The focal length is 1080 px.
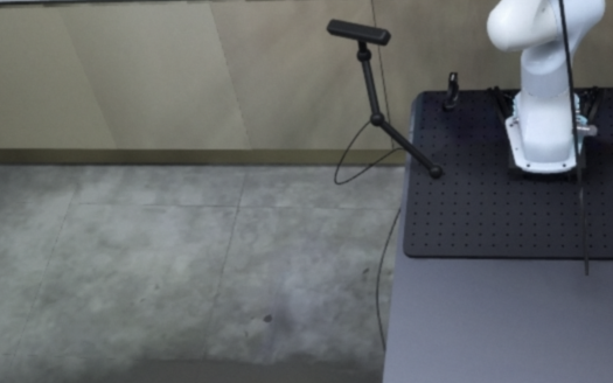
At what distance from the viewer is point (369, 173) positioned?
11.718 ft

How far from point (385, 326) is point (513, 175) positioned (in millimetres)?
833

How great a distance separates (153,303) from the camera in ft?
11.058

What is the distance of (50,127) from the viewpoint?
3.587 meters

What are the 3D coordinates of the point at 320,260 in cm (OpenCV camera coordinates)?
(4.4, 21.6, 337.1)

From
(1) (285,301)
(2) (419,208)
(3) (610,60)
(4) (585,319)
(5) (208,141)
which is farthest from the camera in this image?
(5) (208,141)

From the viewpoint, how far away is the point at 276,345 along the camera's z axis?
3.197 m

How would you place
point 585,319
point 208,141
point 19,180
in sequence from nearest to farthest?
point 585,319 < point 208,141 < point 19,180

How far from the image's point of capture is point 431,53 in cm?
307.9

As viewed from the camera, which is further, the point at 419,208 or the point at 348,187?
the point at 348,187

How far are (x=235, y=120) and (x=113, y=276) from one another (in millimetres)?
631

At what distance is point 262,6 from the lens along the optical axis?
3037 mm

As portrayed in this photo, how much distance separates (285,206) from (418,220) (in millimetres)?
1116

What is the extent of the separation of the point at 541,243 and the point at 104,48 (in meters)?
1.534

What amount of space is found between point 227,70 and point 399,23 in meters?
0.567

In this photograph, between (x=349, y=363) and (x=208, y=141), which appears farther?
(x=208, y=141)

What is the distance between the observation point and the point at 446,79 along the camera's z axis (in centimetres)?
315.2

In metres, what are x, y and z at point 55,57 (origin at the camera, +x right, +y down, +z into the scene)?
(-0.773, -0.412, 3.324)

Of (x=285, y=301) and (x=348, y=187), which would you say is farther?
(x=348, y=187)

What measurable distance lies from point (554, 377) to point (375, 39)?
2.702 feet

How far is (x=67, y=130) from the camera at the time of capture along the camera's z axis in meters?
3.584

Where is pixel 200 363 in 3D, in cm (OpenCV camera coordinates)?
(-31.3, 50.7, 319.8)

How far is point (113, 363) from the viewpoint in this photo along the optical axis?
3.248 metres
